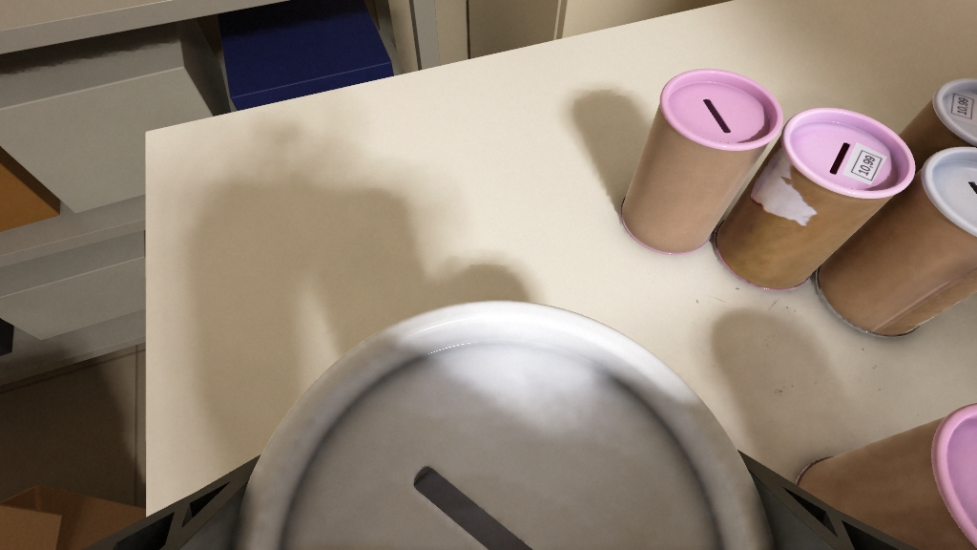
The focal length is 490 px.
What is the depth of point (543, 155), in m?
0.429
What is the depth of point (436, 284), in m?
0.359
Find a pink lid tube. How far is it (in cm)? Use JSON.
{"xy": [672, 187], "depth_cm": 32.1}
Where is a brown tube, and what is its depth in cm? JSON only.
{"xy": [779, 209], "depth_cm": 30.4}
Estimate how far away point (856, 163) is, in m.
0.289
